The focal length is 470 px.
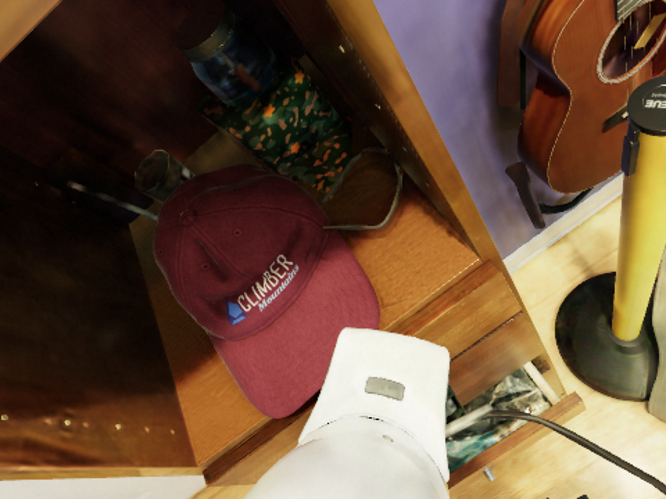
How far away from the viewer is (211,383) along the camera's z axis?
0.493 metres

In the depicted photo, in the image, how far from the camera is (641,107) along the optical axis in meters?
0.467

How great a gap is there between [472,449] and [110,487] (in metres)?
1.133

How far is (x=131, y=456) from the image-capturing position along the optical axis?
404 mm

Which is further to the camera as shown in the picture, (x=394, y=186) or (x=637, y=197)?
(x=637, y=197)

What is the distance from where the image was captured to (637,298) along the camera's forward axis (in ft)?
3.000

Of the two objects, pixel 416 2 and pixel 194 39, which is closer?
pixel 194 39

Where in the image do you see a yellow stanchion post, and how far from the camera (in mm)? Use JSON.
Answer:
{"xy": [620, 348], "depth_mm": 1234}

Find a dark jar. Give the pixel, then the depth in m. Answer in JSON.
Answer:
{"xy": [240, 49], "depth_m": 0.430}

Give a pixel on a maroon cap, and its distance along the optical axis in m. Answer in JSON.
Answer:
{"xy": [272, 300], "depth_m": 0.427}

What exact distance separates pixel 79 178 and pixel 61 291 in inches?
6.75

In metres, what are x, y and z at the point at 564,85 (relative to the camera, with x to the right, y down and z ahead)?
(0.334, -0.238, 0.679)

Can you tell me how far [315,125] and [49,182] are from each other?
32.2 centimetres

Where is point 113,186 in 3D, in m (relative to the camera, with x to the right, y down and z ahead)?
(-0.277, -0.080, 0.602)

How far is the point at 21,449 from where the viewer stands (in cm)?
33.1

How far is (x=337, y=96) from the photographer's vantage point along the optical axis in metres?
0.563

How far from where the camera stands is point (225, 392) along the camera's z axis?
0.480 m

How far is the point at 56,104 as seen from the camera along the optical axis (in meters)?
0.532

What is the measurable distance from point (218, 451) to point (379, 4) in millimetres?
581

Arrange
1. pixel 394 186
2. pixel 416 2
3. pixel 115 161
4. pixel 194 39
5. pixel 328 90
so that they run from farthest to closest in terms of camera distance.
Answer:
pixel 416 2
pixel 115 161
pixel 328 90
pixel 394 186
pixel 194 39
